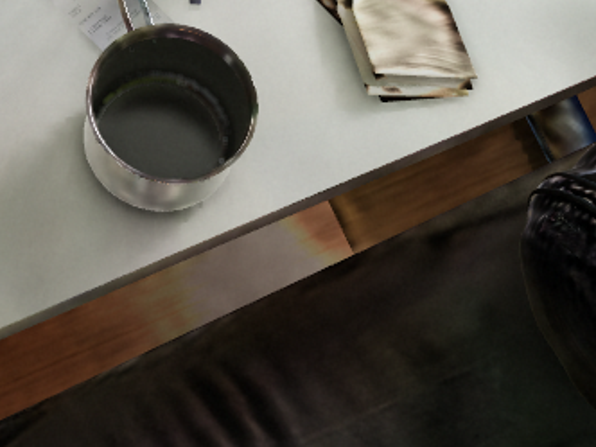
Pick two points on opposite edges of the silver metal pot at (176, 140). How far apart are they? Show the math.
Real size ≈ 14.9 cm
Edge pixels: (96, 59), (245, 65)
Size in the image = √((245 − 96)² + (65 − 59)²) = 149 px
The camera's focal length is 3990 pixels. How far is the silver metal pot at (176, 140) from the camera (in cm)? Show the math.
Distance = focal length × real size ÷ size in the image = 3990 × 14.9 ÷ 149 = 399.0 cm
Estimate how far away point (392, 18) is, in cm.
412.7
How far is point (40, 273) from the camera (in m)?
3.968
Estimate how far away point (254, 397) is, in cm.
417.6
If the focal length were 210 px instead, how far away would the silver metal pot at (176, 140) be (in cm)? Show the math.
Distance = focal length × real size ÷ size in the image = 210 × 14.9 ÷ 149 = 21.0 cm
